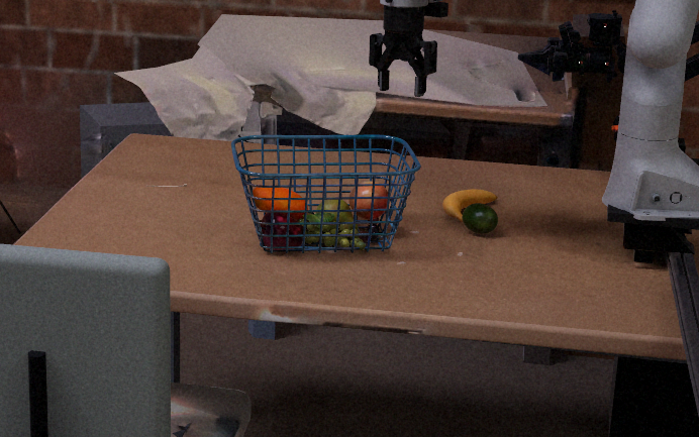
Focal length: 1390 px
In this image, the depth of the spot at pixel (218, 46) is roughly 4.14 m.
In the real scene, the basket near (235, 155) and the banana near (480, 196) are separated by 0.58 m, point to point.
In this photo, of the spot at pixel (319, 34) and the spot at pixel (454, 293), the more distant one is the spot at pixel (319, 34).
The banana near (480, 196) appears at a camera distance of 2.88 m.
From where the picture was taken, the basket near (235, 155) is about 2.57 m away.
The distance of the spot at pixel (100, 255) from the spot at pixel (454, 293) is about 0.67 m.
